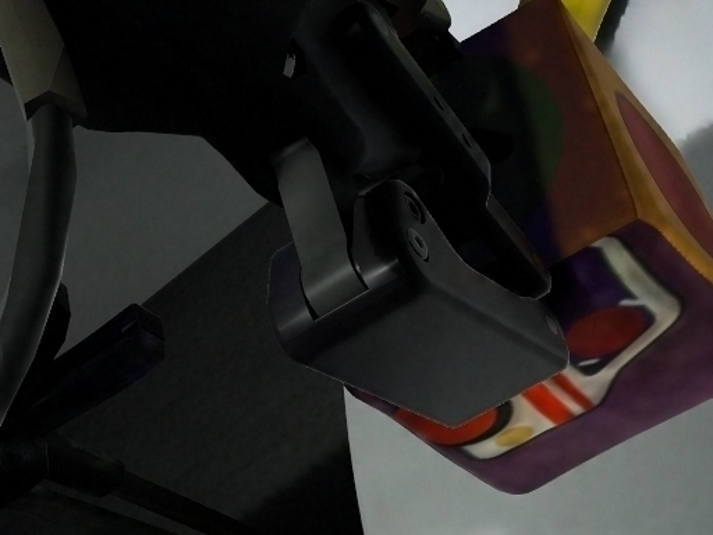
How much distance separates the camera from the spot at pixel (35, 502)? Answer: 0.53 metres
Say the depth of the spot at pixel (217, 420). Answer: 1.61 metres
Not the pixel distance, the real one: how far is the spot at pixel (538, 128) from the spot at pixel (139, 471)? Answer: 1.46 metres
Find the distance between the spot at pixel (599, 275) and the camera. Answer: 0.25 metres
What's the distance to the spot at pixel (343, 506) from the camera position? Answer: 1.43 metres
